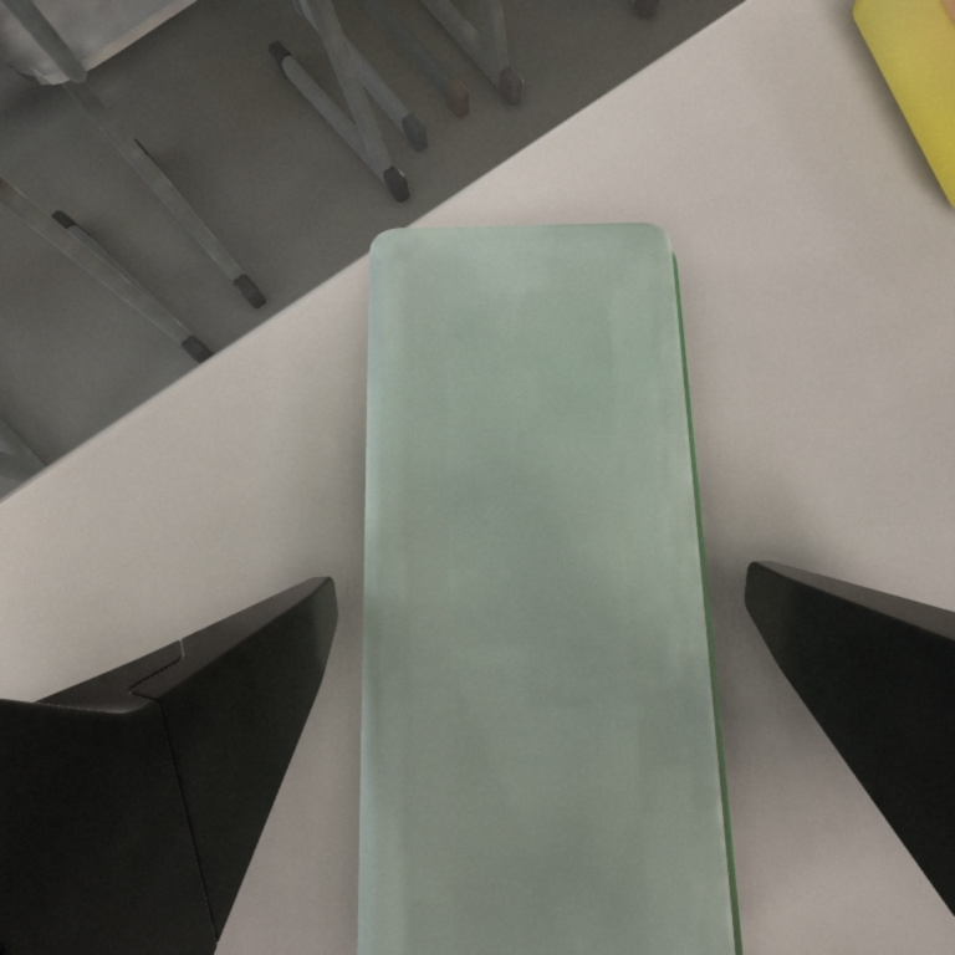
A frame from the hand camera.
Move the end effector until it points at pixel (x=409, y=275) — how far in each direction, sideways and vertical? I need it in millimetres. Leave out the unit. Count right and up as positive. [-27, 64]
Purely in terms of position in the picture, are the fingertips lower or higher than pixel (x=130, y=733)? higher
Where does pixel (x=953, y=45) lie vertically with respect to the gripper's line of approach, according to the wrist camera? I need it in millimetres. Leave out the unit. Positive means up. 123
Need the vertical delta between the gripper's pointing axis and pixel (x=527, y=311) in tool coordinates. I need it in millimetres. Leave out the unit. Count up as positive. 57
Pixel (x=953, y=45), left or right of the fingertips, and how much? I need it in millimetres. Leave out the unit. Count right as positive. 106
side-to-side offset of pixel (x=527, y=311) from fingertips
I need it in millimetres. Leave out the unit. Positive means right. -3
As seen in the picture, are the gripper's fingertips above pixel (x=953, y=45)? no
